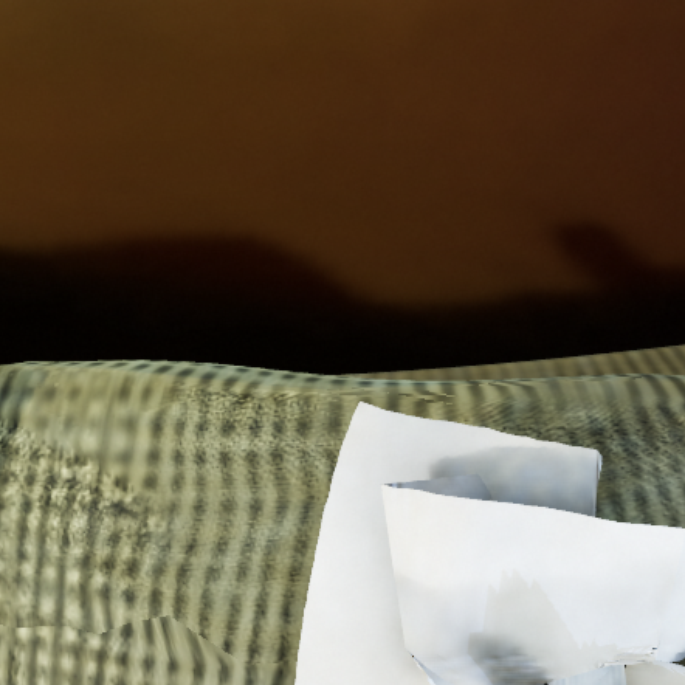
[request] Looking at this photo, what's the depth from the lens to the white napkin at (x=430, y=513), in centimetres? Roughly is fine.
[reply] 11 centimetres
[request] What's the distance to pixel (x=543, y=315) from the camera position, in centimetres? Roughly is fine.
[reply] 83 centimetres
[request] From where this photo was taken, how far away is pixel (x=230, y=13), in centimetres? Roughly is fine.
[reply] 44 centimetres
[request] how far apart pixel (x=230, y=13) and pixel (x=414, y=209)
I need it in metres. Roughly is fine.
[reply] 0.25 metres
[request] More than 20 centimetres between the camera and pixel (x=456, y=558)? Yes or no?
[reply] No
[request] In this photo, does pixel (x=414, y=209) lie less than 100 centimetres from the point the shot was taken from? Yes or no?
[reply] Yes
